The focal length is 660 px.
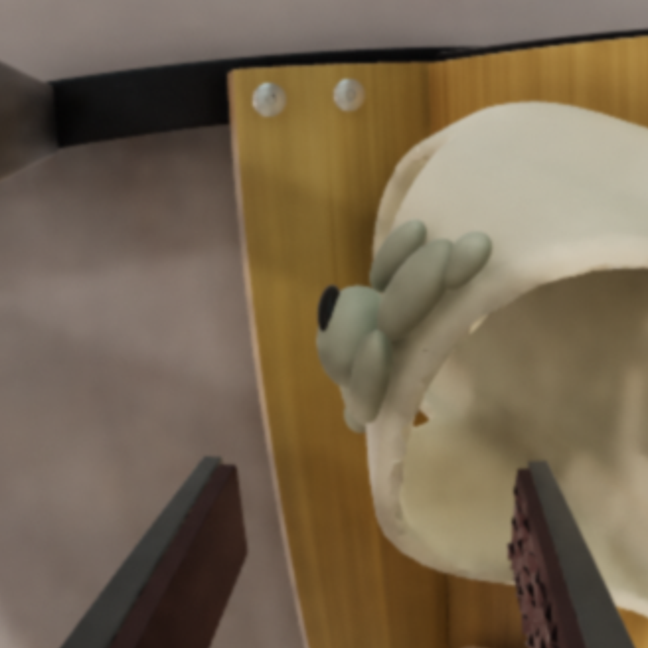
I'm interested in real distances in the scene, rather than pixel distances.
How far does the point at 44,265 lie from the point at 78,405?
6.7cm

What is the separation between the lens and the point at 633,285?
12.1cm

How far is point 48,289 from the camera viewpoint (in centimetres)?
27.6

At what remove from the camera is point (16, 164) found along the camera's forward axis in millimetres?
137

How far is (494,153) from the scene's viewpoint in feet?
0.455

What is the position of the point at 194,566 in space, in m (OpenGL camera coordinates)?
(-0.019, -0.035, -0.090)

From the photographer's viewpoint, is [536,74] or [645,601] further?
[536,74]

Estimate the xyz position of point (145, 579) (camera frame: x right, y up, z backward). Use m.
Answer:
(-0.024, -0.033, -0.081)

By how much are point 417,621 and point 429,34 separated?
300mm

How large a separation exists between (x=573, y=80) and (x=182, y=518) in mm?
144

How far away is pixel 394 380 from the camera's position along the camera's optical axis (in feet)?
0.389

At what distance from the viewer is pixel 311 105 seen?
23.3 centimetres

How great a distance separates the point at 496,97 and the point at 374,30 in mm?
111

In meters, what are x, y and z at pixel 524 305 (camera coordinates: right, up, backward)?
(0.052, 0.005, -0.164)

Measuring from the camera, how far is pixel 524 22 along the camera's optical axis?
30.3cm

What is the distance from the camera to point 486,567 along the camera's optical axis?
0.439ft

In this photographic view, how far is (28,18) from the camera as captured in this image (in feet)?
0.783

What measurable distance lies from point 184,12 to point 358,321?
19.9cm

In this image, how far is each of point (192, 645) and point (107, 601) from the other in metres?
0.018
